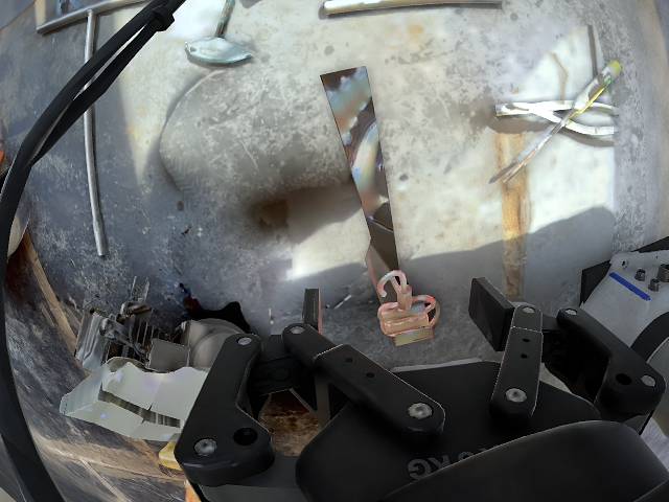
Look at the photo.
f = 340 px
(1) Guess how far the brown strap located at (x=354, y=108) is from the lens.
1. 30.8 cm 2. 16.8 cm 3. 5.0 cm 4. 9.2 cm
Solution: 1
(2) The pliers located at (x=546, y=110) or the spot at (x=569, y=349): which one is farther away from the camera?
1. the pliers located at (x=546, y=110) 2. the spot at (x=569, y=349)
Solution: 1
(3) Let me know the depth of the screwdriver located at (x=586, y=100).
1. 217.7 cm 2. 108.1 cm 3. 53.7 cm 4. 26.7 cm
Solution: 4
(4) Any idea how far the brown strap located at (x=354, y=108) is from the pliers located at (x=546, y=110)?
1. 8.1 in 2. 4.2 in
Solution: 1
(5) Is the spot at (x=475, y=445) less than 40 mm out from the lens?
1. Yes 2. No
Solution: 2
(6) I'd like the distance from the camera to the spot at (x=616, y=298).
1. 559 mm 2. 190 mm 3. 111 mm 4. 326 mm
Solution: 4
